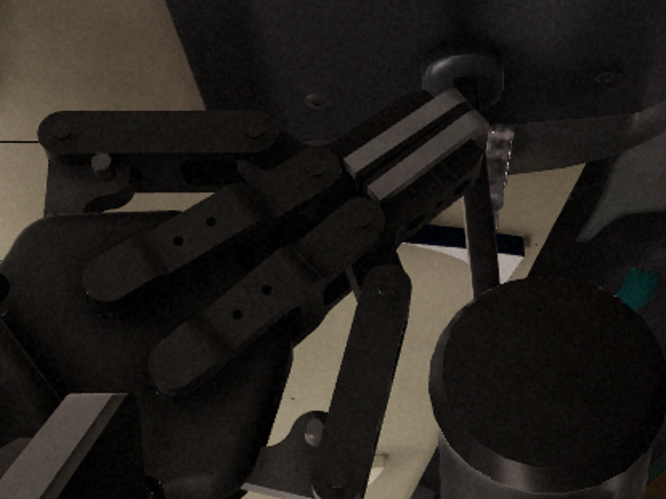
- nearest to cam (the spot at column 175, row 143|the spot at column 395, row 71): spot at column 175, row 143
- nearest to cam (the spot at column 578, row 133|the spot at column 471, row 111): spot at column 471, row 111
- nearest to cam (the spot at column 320, row 270|the spot at column 114, row 400): spot at column 114, row 400
- viewer distance to the spot at column 247, row 307 (centimetres): 30.5
